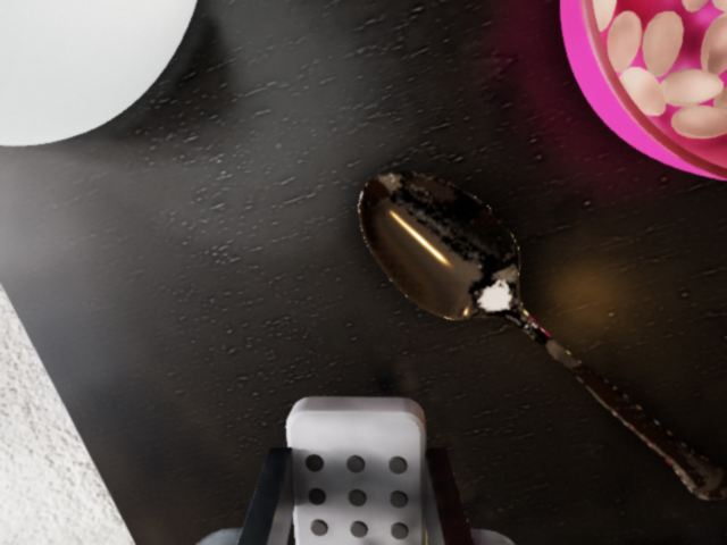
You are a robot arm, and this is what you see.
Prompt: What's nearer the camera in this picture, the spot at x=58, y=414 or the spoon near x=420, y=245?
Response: The spoon near x=420, y=245.

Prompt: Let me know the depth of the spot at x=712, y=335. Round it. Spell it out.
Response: Fifteen centimetres.

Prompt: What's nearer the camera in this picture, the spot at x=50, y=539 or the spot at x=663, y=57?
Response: The spot at x=663, y=57.

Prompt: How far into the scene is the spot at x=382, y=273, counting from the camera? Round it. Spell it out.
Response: Fifteen centimetres.

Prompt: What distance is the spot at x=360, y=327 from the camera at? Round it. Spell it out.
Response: Sixteen centimetres.

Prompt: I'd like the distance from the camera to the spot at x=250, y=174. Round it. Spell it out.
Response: Fifteen centimetres.

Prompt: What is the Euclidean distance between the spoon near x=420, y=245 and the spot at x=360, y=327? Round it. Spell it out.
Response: Four centimetres.

